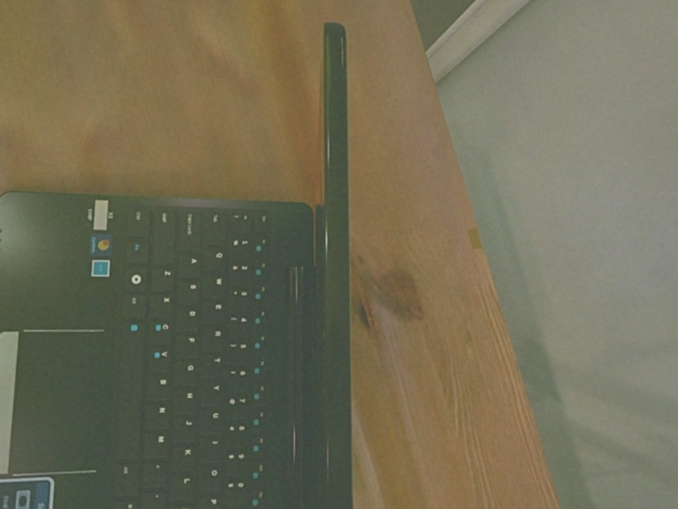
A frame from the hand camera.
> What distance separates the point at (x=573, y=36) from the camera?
60.0 cm
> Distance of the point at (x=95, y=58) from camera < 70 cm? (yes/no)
yes
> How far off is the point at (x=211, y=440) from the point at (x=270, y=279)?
10.9 cm
